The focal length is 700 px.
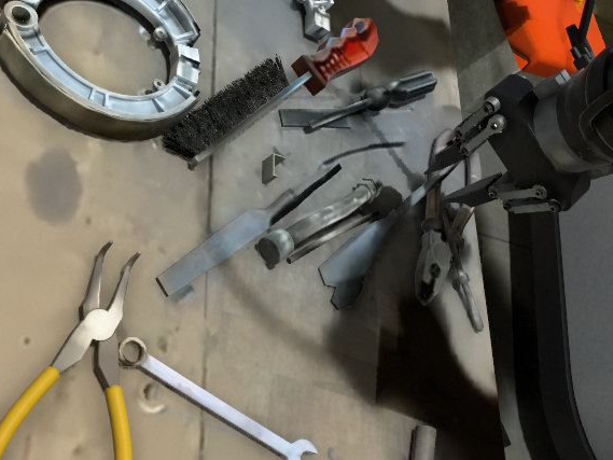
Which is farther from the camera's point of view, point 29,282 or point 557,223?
point 557,223

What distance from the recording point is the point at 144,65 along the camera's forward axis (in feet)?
1.55

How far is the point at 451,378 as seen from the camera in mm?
549

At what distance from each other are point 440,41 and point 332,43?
0.18 m

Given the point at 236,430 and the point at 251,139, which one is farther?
the point at 251,139

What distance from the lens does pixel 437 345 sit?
55.2cm

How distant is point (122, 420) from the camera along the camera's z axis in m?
0.37

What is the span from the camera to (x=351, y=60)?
57.7 centimetres

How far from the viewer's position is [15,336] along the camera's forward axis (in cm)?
36.3

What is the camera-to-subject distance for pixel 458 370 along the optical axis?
1.826 ft

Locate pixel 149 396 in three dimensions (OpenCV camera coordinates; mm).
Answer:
(-88, 94, 395)

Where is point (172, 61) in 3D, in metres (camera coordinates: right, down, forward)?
(-0.091, -0.114, 0.476)

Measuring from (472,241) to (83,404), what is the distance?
1.233 feet

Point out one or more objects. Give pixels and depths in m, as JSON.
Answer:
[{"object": "red handled wire brush", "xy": [238, 114], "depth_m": 0.492}, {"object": "brown handled pliers", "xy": [440, 260], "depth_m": 0.570}, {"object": "grey flat file", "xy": [237, 232], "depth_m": 0.467}, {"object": "yellow handled bent-nose pliers", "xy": [72, 349], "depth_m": 0.369}]

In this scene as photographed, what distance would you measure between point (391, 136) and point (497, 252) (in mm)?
513

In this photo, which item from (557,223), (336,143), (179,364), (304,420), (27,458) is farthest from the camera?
(557,223)

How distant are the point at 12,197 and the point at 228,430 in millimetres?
182

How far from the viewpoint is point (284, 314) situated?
47.2cm
